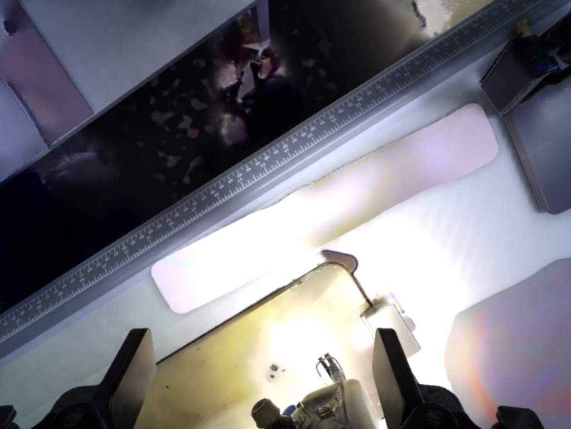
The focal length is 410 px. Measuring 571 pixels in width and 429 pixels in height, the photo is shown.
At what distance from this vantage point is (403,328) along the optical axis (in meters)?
0.39

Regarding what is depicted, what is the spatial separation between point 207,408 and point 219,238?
17.5cm

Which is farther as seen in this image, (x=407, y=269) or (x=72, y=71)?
(x=72, y=71)

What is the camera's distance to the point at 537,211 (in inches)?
15.04

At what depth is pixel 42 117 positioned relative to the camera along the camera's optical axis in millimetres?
636

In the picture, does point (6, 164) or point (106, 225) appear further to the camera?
point (106, 225)

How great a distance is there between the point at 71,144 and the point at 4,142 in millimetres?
460

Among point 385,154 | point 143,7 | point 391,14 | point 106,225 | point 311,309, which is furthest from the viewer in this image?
point 106,225

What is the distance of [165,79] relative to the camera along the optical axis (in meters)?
1.06

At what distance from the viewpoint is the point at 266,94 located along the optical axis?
3.520 feet

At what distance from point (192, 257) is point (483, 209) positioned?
0.907 ft

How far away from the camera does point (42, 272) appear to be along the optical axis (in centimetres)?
96.6

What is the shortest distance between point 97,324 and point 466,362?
359 millimetres

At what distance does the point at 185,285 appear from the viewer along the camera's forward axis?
38.2 centimetres

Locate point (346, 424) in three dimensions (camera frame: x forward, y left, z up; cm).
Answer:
(25.8, -3.9, -13.3)

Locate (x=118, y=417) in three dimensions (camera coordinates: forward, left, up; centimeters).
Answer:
(12.4, 5.1, -6.2)

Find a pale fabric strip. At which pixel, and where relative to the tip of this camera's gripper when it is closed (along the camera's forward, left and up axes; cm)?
[181,281], offset (21.2, 8.9, -1.7)

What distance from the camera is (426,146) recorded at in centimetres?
36.6
